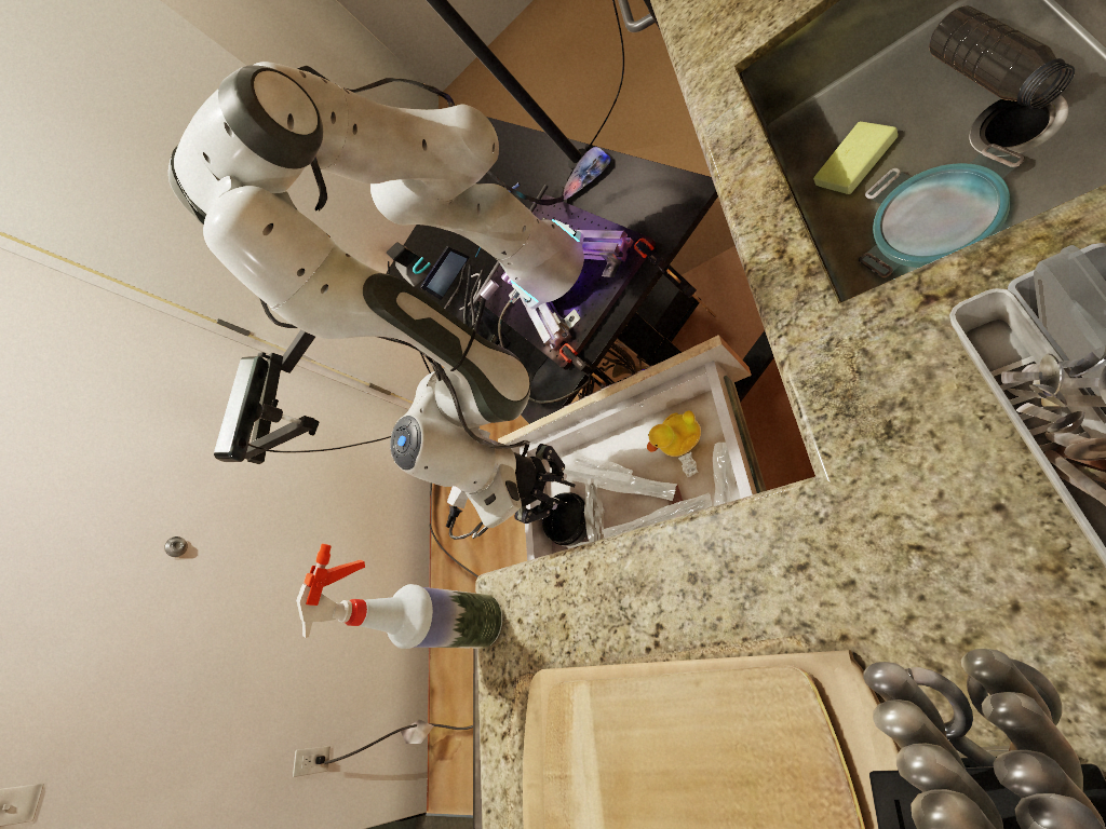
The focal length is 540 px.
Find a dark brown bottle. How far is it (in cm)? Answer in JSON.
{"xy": [992, 40], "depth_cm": 74.3}
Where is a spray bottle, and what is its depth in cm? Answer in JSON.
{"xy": [429, 615], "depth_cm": 73.6}
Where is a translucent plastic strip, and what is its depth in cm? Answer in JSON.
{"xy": [625, 481], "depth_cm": 92.3}
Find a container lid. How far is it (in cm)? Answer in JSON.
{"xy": [938, 226], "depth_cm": 76.3}
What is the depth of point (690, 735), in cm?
58.4
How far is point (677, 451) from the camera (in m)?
0.855
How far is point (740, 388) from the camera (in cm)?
156.6
